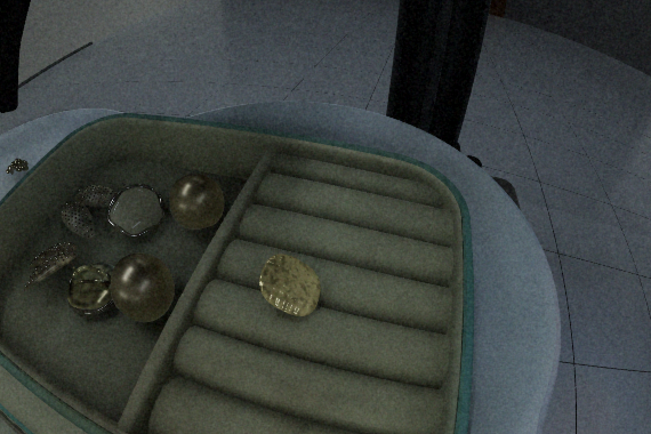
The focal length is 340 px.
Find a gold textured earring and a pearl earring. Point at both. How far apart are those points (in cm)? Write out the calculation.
Gold textured earring: pixel (282, 287), depth ≈ 7.4 cm
Pearl earring: pixel (145, 280), depth ≈ 8.1 cm
Gap in the image plane ≈ 3.7 cm
Depth gap = 8.1 - 7.4 = 0.7 cm
Total distance = √(gap in the image plane² + depth gap²) = √(3.7² + 0.7²) = 3.8 cm
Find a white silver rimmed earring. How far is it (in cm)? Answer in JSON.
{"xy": [131, 216], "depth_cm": 10.8}
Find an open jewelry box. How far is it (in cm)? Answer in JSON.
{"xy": [367, 392], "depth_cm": 6.4}
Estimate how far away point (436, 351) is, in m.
0.070
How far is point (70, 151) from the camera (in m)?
0.119
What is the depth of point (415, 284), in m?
0.082
